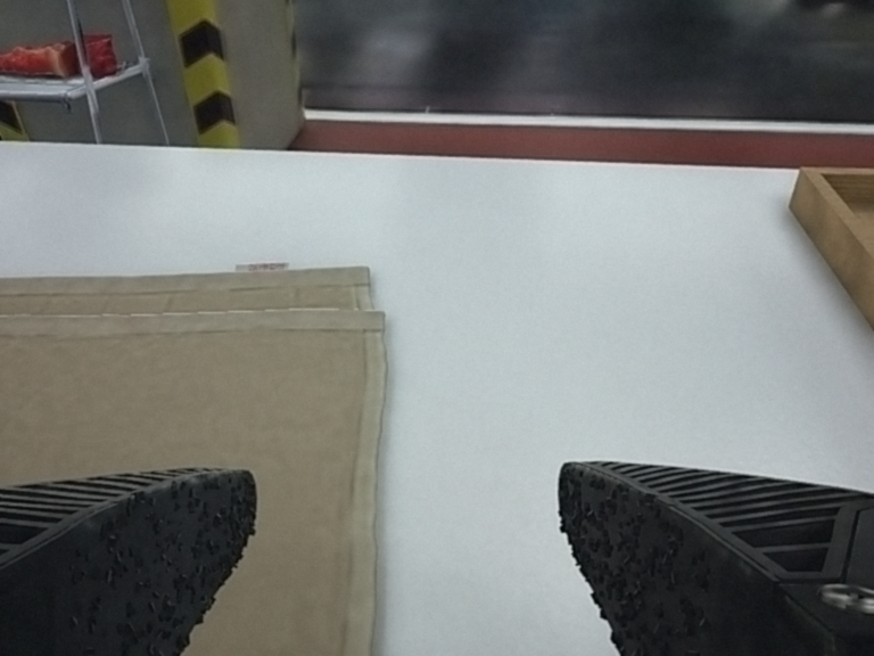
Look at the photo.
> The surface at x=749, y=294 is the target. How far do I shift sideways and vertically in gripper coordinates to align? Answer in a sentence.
To line the gripper up with the surface at x=749, y=294 in its own frame, it should move 15.6 cm to the right and 3.5 cm up.
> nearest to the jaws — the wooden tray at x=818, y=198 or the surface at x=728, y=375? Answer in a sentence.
Of the wooden tray at x=818, y=198 and the surface at x=728, y=375, the fingers are closer to the surface at x=728, y=375.
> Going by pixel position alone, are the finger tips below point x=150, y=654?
No.
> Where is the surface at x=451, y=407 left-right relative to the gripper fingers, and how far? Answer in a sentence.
The TCP must translate sideways to align with the surface at x=451, y=407, by 1.1 cm to the right.
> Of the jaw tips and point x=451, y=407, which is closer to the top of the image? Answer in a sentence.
Point x=451, y=407 is nearer the top of the image than the jaw tips.
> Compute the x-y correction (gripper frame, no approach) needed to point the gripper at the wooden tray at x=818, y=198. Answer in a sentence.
Aligning the claw with the wooden tray at x=818, y=198 in the end effector's frame takes 20.8 cm to the right and 8.6 cm up.
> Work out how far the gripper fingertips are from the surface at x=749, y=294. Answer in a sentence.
From the fingertips, the distance to the surface at x=749, y=294 comes to 27.0 cm.
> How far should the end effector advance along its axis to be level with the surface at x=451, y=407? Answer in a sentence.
The axial distance from the jaws to the surface at x=451, y=407 is 15.3 cm.
